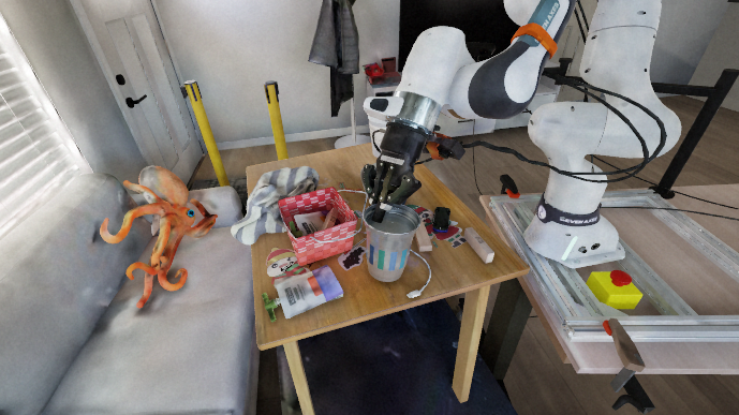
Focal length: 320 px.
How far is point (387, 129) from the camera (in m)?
0.57
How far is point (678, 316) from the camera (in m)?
0.68
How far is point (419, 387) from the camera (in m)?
0.93
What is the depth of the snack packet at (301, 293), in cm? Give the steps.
Actual size ≈ 11.4 cm
Endpoints: (275, 304), (336, 279)
Size in the image = sqrt((336 - 275)^2 + (304 - 279)^2) = 66 px
Depth = focal length * actual size / size in the image = 320 * 11.4 / 66 = 55.3 cm
